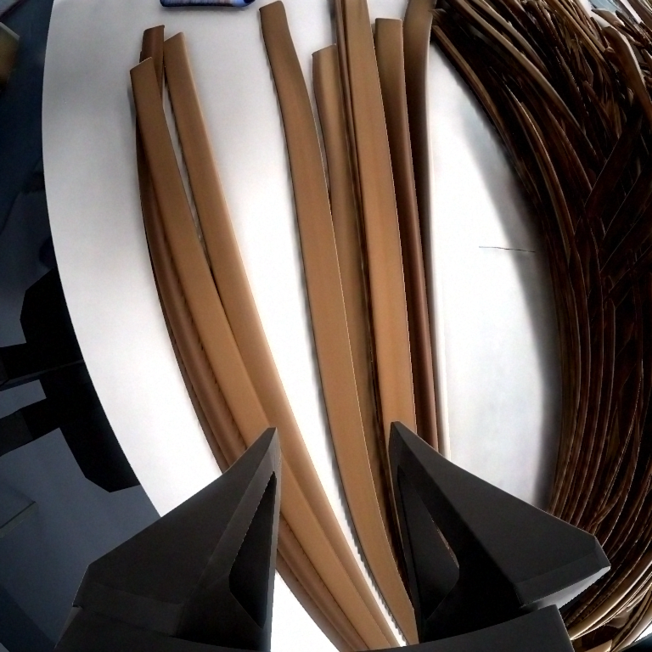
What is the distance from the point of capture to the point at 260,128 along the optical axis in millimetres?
165

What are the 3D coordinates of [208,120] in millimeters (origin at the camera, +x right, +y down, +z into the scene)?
(-70, -123, 163)

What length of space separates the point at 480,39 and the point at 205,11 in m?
0.195

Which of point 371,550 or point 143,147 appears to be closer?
point 143,147

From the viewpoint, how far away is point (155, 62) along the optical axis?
150 mm

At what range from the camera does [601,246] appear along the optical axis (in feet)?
0.438

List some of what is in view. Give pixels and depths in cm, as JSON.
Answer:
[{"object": "long brown strip", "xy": [200, 369], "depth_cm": 16.7}]

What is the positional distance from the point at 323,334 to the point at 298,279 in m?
0.032

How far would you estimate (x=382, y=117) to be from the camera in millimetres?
154

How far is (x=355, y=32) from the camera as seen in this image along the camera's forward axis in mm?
149

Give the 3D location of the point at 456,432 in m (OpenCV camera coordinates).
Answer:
(0.078, 0.063, 0.181)

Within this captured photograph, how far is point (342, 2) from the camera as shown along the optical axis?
0.147 metres

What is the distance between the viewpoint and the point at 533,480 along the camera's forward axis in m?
0.185

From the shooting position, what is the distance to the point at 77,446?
2.245ft

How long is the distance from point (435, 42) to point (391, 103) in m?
0.077

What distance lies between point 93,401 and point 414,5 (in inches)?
27.54
